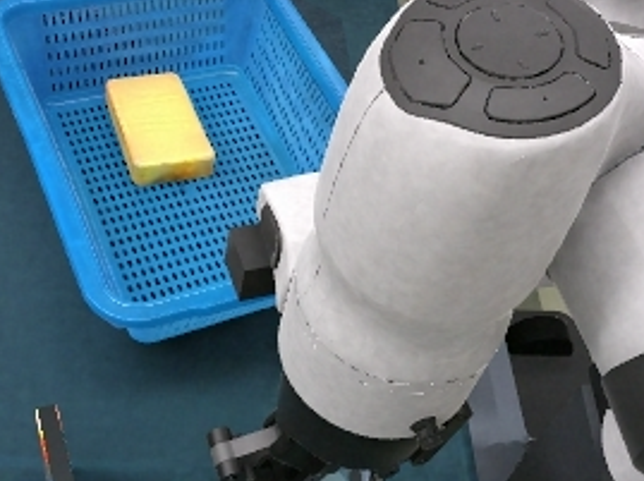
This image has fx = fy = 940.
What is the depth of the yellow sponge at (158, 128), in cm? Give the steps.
Actual size ≈ 7.1 cm
Edge pixels: (119, 141), (195, 116)
Size in pixels = √((195 - 119)² + (141 - 116)²) = 80 px
Depth = focal length × actual size / size in pixels = 940 × 7.1 / 80 = 83.4 cm
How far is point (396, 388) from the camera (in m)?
0.352
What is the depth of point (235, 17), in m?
0.903
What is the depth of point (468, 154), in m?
0.264
